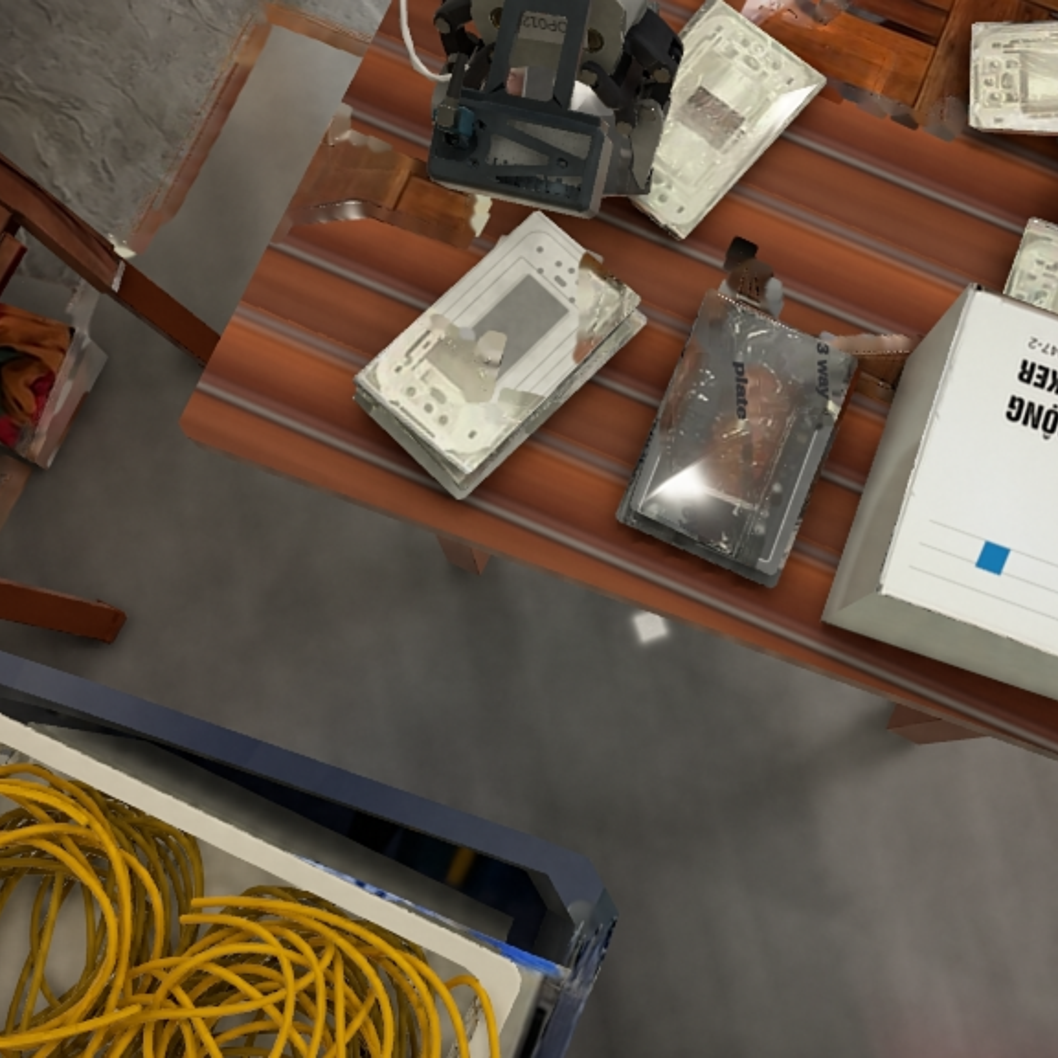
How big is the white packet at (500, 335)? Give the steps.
Actual size ≈ 12.6 cm
Opposite edges: (409, 428), (585, 250)
Size in pixels = √((585 − 409)² + (428 − 250)²) = 250 px
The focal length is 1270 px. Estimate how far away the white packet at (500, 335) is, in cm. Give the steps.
Depth = focal length × actual size / size in pixels = 1270 × 12.6 / 250 = 64.0 cm
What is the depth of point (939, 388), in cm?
58.9
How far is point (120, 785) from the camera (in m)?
0.723
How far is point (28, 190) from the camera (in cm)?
97.6
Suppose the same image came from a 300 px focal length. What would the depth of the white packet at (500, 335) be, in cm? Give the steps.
Depth = focal length × actual size / size in pixels = 300 × 12.6 / 250 = 15.1 cm
